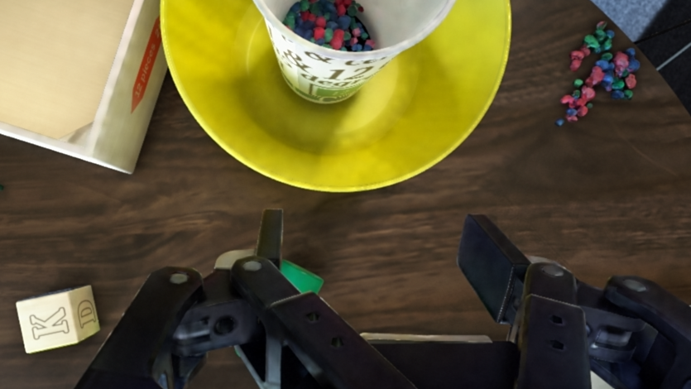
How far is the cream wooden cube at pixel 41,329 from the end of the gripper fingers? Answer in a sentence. From the end effector fingertips to the cream wooden cube at pixel 41,329 it is 19.3 cm.
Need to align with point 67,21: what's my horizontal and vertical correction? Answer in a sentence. Getting the TCP in line with point 67,21 takes 16.8 cm to the left and 7.0 cm up.
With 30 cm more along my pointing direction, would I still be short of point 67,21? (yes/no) no
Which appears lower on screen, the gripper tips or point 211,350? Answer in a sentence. In the 2D image, point 211,350 appears lower than the gripper tips.
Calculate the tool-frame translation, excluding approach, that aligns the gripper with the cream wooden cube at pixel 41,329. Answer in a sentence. Aligning the claw with the cream wooden cube at pixel 41,329 in the end effector's frame takes 16.9 cm to the left and 8.3 cm down.
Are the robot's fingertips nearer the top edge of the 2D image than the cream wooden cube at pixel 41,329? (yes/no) Yes.
